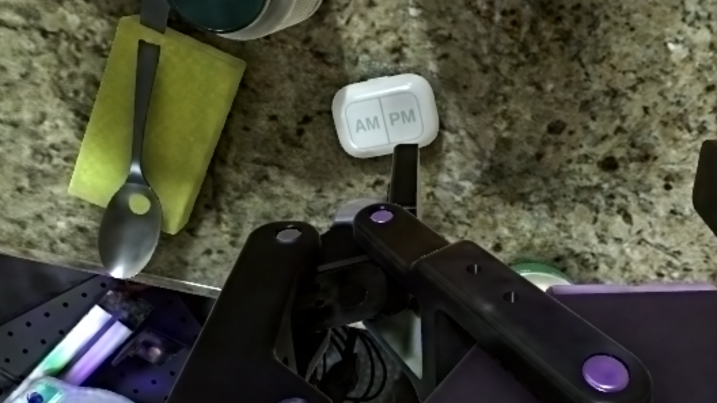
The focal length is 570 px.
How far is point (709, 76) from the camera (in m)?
0.343
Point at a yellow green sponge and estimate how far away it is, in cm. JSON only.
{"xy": [171, 160], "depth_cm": 33.7}
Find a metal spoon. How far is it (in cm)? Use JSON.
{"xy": [140, 236], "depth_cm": 34.5}
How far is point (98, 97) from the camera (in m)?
0.326
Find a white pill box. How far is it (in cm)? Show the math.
Position in the image: (386, 101)
Edges: (335, 125), (435, 104)
Span in pixels = √((435 − 335)² + (125 − 104)²) = 102 px
Physical span ≈ 5.9 cm
Distance = focal length × physical span ÷ span in pixels = 570 × 5.9 ÷ 102 = 33.0 cm
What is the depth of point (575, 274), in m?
0.379
